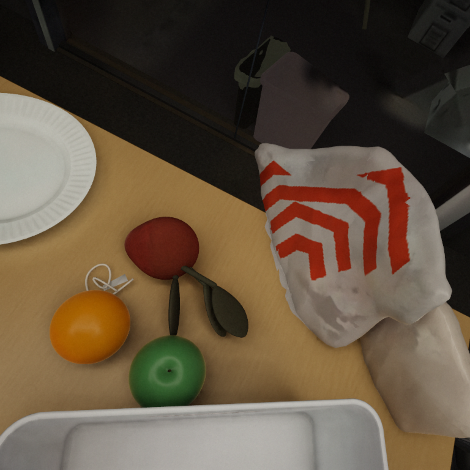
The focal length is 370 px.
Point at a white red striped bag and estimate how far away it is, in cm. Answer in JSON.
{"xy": [354, 201], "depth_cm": 45.5}
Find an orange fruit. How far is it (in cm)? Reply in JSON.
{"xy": [93, 325], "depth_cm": 37.8}
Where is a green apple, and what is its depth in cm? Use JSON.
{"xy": [165, 380], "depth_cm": 36.1}
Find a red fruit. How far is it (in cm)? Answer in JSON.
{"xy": [157, 238], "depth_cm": 42.1}
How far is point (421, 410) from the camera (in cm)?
43.2
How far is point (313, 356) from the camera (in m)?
0.488
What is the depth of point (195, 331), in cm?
46.1
